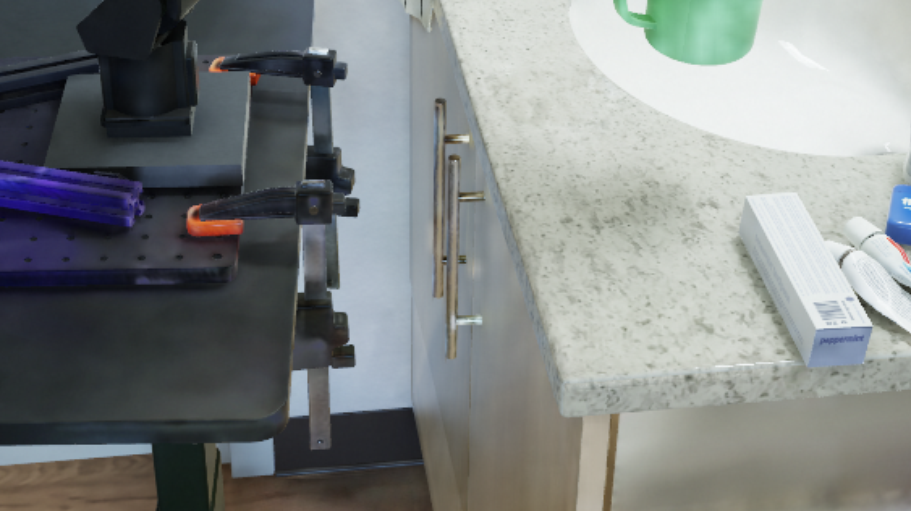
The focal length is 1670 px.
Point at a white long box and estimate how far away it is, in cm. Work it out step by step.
Location: (775, 223)
Edges: (771, 298), (836, 262)
Size in the image = sqrt((836 - 771)^2 + (298 - 262)^2) = 74 px
Physical size ≈ 4.5 cm
Distance from the camera = focal length * physical size / size in the image = 1670 * 4.5 / 74 = 101.6 cm
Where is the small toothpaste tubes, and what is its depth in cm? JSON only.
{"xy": [858, 267], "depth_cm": 103.2}
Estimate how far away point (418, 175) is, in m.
1.83
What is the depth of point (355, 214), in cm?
138.7
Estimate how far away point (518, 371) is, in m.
1.26
